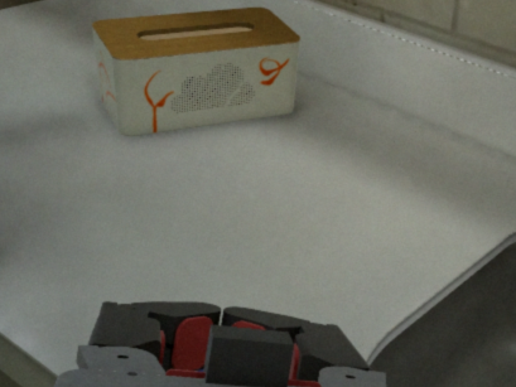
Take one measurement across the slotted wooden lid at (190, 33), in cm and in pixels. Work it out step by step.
True size ≈ 22.1 cm
Edge pixels: (102, 41), (287, 25)
Size in the image = √((287 - 102)² + (41 - 25)²) = 186 px
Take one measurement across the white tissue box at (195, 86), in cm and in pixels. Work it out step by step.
True size ≈ 22.9 cm
Edge pixels: (98, 81), (295, 93)
Size in the image = √((295 - 98)² + (93 - 81)²) = 197 px
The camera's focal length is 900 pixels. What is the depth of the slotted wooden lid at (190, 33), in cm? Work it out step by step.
Depth = focal length × true size / size in the image = 900 × 22.1 / 186 = 106.9 cm
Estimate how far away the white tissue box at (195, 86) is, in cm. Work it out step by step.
Depth = focal length × true size / size in the image = 900 × 22.9 / 197 = 104.6 cm
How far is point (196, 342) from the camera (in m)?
0.573
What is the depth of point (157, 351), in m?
0.504
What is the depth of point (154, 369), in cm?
45.1
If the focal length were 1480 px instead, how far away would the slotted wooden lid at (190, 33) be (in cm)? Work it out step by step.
Depth = focal length × true size / size in the image = 1480 × 22.1 / 186 = 175.8 cm
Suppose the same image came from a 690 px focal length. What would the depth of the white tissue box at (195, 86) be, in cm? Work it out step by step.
Depth = focal length × true size / size in the image = 690 × 22.9 / 197 = 80.2 cm
